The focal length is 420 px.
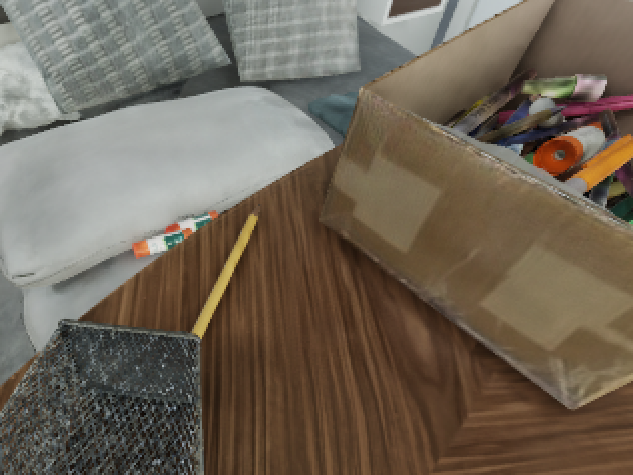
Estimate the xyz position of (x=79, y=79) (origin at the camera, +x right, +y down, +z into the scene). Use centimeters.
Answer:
(-61.7, -40.1, 103.0)

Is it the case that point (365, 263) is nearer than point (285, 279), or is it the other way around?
point (285, 279)

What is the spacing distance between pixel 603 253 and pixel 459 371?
0.318 feet

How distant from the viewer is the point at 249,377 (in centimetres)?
24.1

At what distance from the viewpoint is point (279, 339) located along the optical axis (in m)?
0.264

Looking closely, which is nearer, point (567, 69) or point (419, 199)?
point (419, 199)

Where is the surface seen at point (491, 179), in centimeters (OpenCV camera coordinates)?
(7.8, -2.3, 24.0)

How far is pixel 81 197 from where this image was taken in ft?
1.944

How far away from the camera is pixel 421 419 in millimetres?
248

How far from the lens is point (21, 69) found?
48.54 inches

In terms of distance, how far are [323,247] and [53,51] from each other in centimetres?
107.0

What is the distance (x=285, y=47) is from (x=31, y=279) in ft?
3.639

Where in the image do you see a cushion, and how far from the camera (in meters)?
(137, 35), 1.070 meters

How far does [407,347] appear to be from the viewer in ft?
0.918

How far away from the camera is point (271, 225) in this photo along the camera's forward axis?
1.091ft

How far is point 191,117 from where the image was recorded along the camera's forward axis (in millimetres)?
818

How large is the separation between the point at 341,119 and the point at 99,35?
2.248 feet
